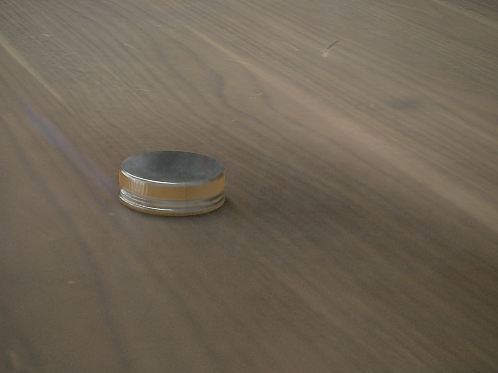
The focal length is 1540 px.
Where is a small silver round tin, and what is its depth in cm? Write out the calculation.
Location: (183, 195)
Edges: (119, 182), (224, 184)
Apparent span = sqrt((224 - 119)^2 + (184 - 182)^2) = 105 px
Actual span: about 3.8 cm
Distance from the camera = focal length * actual span / apparent span = 1540 * 3.8 / 105 = 55.7 cm
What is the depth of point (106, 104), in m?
0.69
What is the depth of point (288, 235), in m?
0.54
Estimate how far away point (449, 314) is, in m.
0.48
